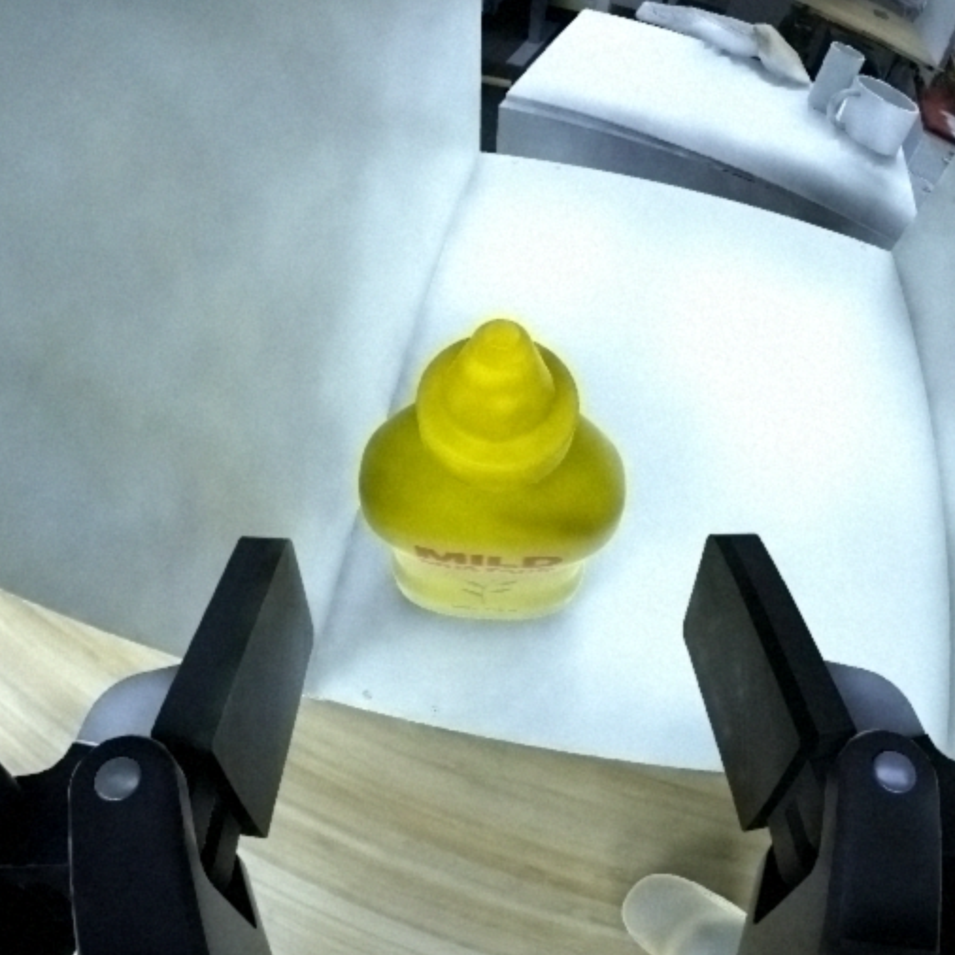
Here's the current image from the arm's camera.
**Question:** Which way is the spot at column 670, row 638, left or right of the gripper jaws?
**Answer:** right

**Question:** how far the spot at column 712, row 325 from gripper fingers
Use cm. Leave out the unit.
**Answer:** 30.8

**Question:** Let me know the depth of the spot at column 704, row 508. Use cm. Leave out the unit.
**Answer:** 29.8

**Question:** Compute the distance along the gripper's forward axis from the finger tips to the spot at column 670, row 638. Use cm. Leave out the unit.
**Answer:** 11.9

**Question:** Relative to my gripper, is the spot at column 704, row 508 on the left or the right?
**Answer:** right

